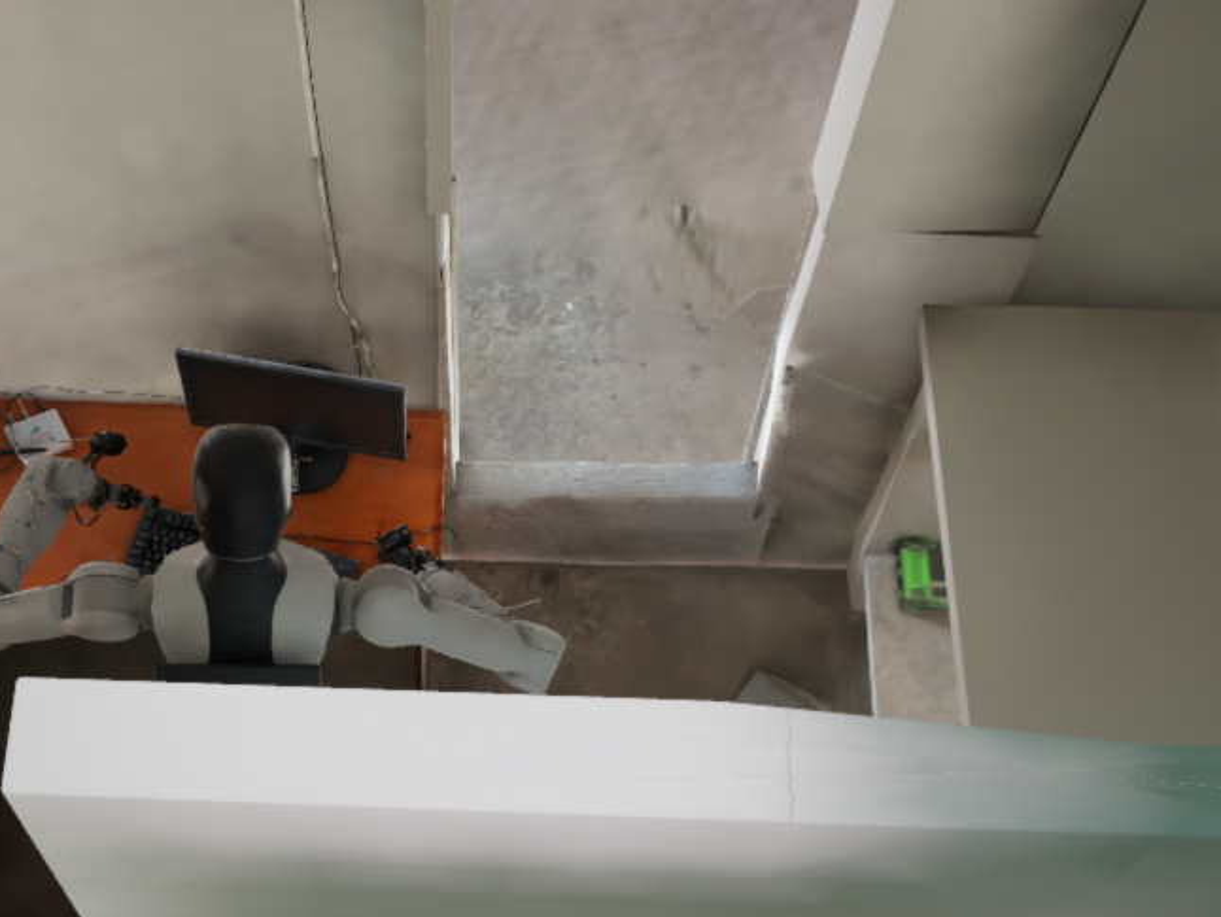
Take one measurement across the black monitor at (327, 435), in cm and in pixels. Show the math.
Real size ~ 46.5 cm
Endpoints: (187, 411), (405, 449)
Size in the image = sqrt((405 - 187)**2 + (449 - 411)**2) = 221 px
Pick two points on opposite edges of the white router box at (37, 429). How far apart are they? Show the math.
Real size ~ 11.3 cm
Endpoints: (9, 441), (60, 421)
Size in the image = sqrt((60 - 9)**2 + (441 - 421)**2) = 55 px
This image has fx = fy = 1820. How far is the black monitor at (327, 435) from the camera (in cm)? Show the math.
Distance from the camera = focal length * real size / size in the image = 1820 * 46.5 / 221 = 382.9 cm
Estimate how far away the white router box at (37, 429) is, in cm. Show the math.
Distance from the camera = focal length * real size / size in the image = 1820 * 11.3 / 55 = 373.9 cm
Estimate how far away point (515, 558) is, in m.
4.663
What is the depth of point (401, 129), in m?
3.173
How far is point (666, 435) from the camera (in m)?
4.909
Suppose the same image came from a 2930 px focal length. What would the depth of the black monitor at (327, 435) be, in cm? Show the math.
Distance from the camera = focal length * real size / size in the image = 2930 * 46.5 / 221 = 616.5 cm
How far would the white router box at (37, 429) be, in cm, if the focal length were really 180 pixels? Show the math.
Distance from the camera = focal length * real size / size in the image = 180 * 11.3 / 55 = 37.0 cm
